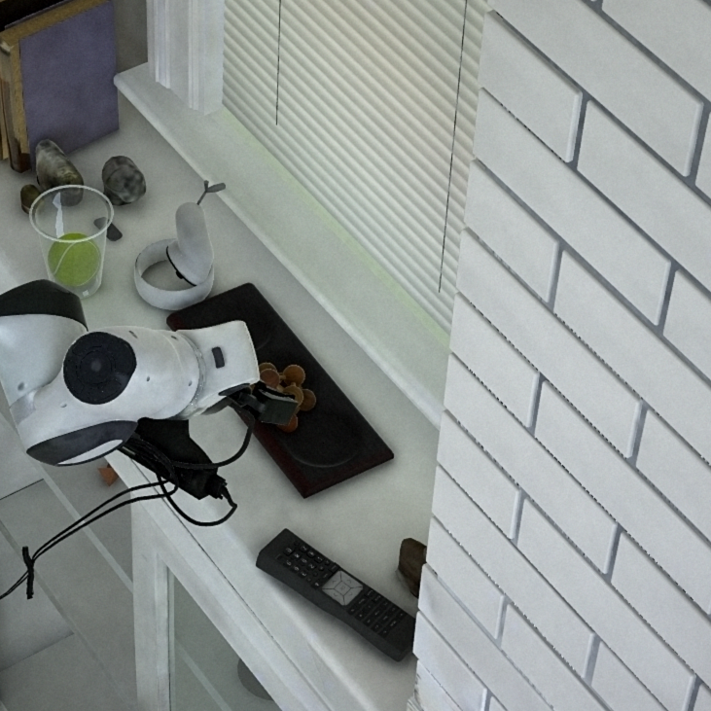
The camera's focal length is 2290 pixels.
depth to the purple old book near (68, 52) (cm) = 271
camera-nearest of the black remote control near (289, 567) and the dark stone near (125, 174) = black remote control
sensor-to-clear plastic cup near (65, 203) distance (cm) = 262
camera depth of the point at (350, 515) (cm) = 244
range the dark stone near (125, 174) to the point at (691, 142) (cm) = 139
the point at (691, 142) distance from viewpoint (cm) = 142
